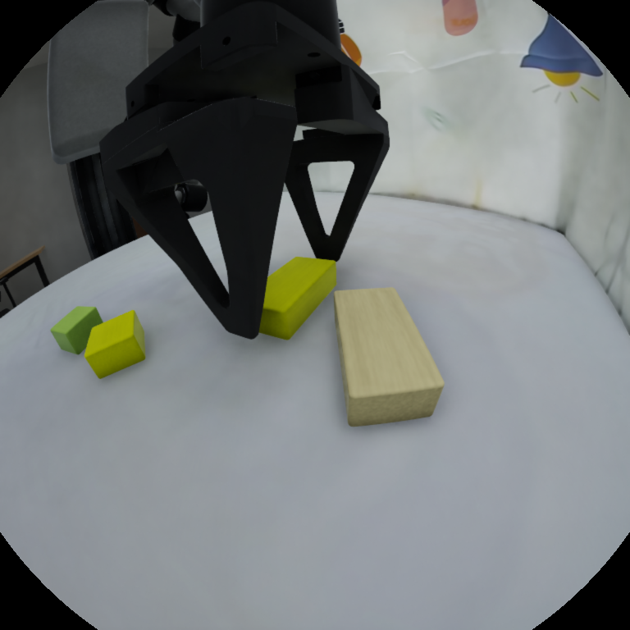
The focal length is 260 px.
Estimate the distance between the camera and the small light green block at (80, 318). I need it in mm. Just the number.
111
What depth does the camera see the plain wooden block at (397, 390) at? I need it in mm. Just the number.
65
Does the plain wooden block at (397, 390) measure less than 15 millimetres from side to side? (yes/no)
no
